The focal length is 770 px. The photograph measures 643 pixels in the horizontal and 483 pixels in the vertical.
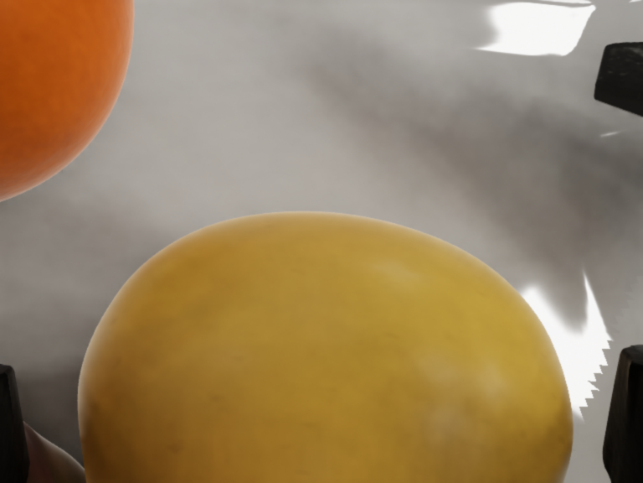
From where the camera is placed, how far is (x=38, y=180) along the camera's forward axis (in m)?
0.13

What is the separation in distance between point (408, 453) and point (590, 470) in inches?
4.52

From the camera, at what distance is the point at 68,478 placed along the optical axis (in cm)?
12.1

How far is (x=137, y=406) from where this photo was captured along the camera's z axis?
93 millimetres

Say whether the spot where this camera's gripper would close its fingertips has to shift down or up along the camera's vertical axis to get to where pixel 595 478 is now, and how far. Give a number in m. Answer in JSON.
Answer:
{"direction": "down", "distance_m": 0.031}

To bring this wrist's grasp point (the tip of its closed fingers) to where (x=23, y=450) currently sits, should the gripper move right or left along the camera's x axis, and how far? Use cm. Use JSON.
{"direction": "left", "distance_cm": 4.4}

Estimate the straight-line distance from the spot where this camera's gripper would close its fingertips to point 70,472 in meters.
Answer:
0.04

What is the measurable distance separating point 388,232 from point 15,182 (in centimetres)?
6.5

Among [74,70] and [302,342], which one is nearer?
[302,342]

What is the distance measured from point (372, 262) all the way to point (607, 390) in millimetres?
125

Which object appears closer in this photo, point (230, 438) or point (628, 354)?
point (230, 438)

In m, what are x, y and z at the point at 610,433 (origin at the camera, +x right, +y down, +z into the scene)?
(0.044, 0.029, 0.118)

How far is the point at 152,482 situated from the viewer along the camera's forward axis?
91 millimetres

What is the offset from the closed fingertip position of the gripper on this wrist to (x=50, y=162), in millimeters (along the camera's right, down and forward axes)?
(-45, -38, 11)

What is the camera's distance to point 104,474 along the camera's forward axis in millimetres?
98

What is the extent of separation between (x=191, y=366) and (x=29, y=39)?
0.05 metres

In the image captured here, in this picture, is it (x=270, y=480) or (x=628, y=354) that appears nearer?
(x=270, y=480)

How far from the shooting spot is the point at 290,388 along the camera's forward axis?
0.09 m

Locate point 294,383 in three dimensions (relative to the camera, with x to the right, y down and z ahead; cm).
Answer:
(-0.3, 1.6, 8.5)

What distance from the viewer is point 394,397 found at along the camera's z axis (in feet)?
0.28

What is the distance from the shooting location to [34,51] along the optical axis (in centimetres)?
10.9

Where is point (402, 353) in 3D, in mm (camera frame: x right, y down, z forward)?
(9, 13, 87)

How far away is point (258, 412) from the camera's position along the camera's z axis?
0.09 m

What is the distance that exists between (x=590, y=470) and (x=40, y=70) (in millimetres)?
148

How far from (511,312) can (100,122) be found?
0.08 metres
